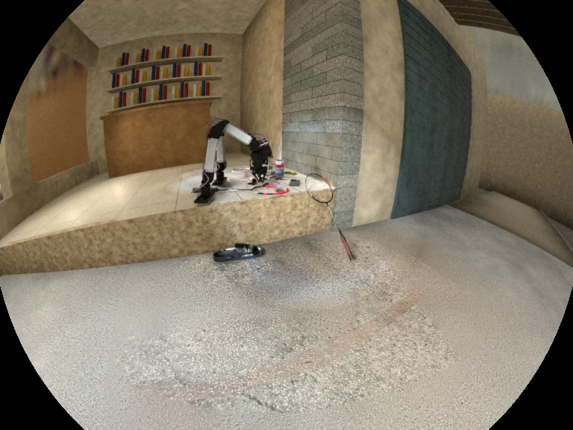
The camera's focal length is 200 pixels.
camera to the spot at pixel (98, 192) distance pls
Answer in a sentence.
=> From where the picture was taken, the spot at pixel (98, 192) is about 1.45 meters away.
Is the black slide slipper @ (241, 250) nearer to the camera than the spot at pixel (145, 325), or the other way round? Answer in a sentence.
=> Of the spot at pixel (145, 325) and the black slide slipper @ (241, 250), the shallower in depth is the spot at pixel (145, 325).
I want to know how far the spot at pixel (163, 287) is from the black slide slipper @ (241, 250). Answer in a sentence.
=> Between the spot at pixel (163, 287) and the black slide slipper @ (241, 250), the distance is 0.49 meters.
Tell me the distance between the camera and the spot at pixel (285, 57). Answer in a sentence.
=> The range from the camera to the spot at pixel (285, 57) is 1.75 meters.
